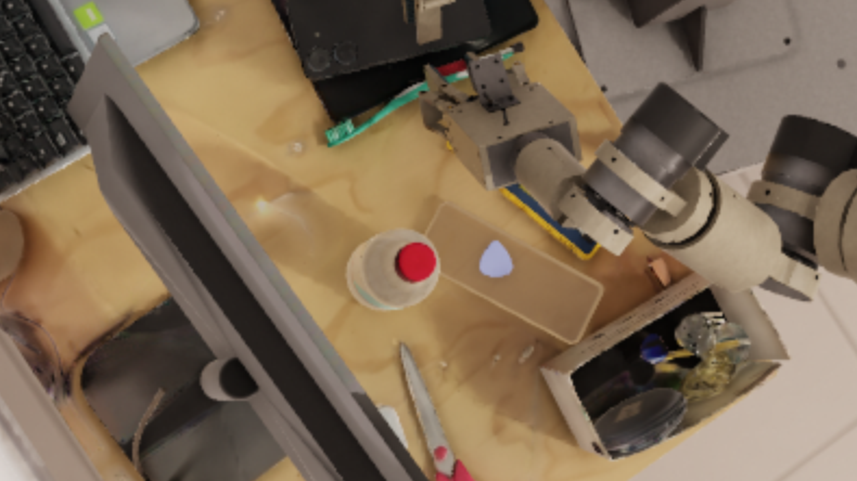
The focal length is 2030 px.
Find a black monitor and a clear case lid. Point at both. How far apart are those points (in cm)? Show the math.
Black monitor: pixel (213, 434), depth ≈ 172.3 cm
Clear case lid: pixel (528, 297), depth ≈ 183.0 cm
Gap across the image ≈ 28.6 cm
Depth gap = 183.0 - 172.3 = 10.7 cm
Distance = √(gap across the image² + depth gap²) = √(28.6² + 10.7²) = 30.5 cm
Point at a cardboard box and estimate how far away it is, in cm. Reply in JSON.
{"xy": [554, 373], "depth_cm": 177.8}
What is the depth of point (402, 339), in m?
1.799
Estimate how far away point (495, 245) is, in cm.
182.6
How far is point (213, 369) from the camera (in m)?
1.604
